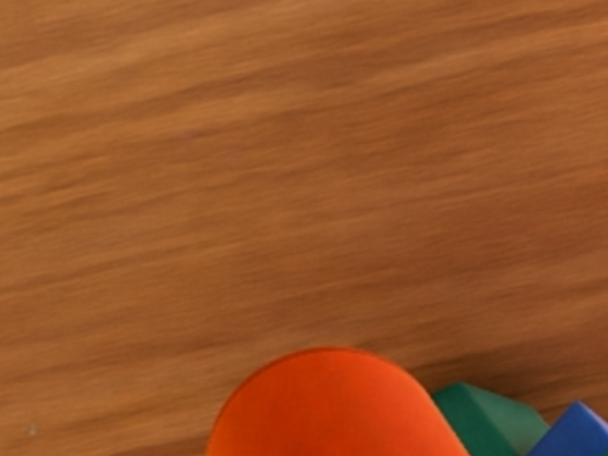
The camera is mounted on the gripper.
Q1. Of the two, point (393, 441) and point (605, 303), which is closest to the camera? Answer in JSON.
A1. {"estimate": "point (393, 441)"}

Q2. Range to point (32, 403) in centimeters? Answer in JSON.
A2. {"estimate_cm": 30.8}

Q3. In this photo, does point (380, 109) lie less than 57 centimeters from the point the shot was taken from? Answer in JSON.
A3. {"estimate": true}

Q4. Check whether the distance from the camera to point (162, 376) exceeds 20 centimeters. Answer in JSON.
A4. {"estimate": true}

